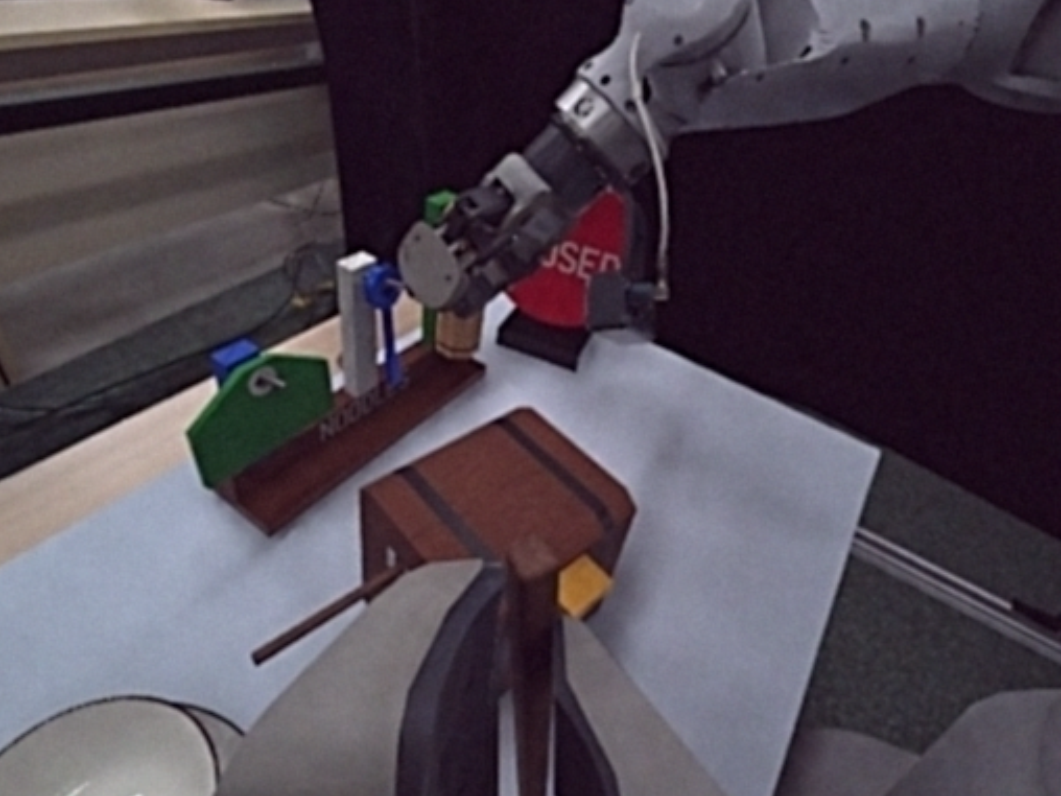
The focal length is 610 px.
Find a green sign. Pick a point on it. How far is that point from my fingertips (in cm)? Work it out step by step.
Where the fingertips would meet: pixel (532, 616), depth ≈ 10.4 cm
Green sign: pixel (224, 420), depth ≈ 40.1 cm
Ahead = object depth − fingertip depth = 40.1 − 10.4 = 29.7 cm
Right of the fingertips ≈ -20.5 cm
Down from the fingertips ≈ 0.4 cm
Total distance = √(ahead² + right² + down²) = √(29.7² + (-20.5)² + 0.4²) = 36.1 cm
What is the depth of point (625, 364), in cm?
71.9
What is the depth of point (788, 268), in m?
1.57
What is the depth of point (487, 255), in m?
0.40
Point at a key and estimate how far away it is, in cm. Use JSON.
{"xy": [381, 272], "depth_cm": 46.3}
